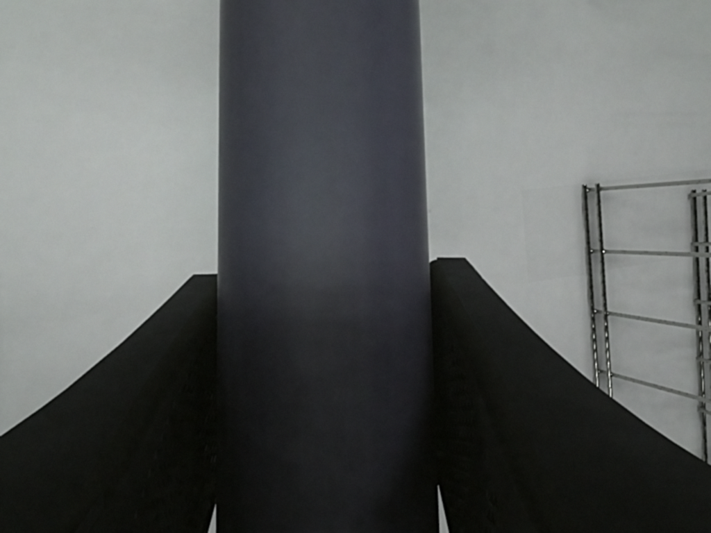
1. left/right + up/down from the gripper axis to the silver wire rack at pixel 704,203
21.9 cm to the right, then 10.9 cm down
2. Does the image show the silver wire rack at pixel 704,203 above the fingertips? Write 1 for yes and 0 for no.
1
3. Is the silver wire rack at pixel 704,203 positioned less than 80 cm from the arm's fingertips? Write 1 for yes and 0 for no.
1
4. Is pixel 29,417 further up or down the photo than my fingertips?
down
